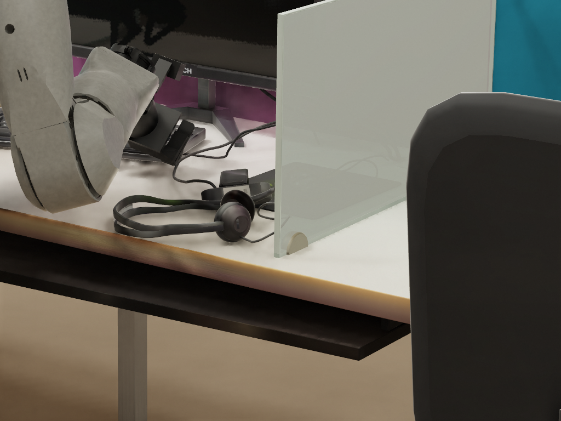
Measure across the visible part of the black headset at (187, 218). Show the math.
Actual size ≈ 17.9 cm
Endpoints: (113, 223), (254, 214)
Apparent size = √((254 - 113)² + (223 - 214)²) = 141 px
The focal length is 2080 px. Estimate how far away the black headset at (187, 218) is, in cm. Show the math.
Depth = focal length · actual size / apparent size = 2080 · 17.9 / 141 = 264.1 cm
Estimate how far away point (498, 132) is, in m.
2.008
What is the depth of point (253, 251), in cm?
255.5
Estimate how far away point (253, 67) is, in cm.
303.8
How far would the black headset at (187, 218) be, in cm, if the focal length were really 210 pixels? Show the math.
Depth = focal length · actual size / apparent size = 210 · 17.9 / 141 = 26.7 cm
